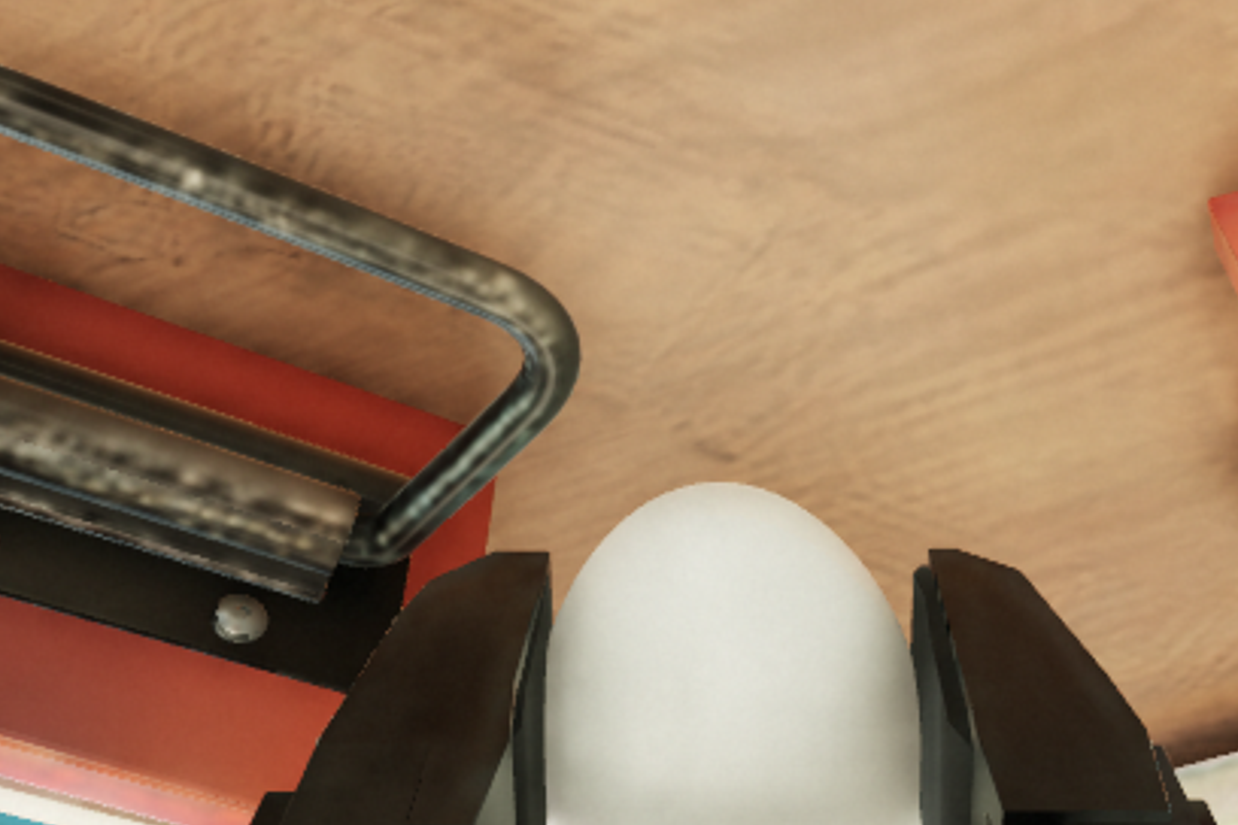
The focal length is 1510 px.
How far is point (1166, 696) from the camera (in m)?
0.32
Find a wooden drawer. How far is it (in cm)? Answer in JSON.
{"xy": [189, 514], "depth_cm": 22.0}
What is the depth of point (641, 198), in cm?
24.8
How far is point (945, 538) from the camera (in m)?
0.29
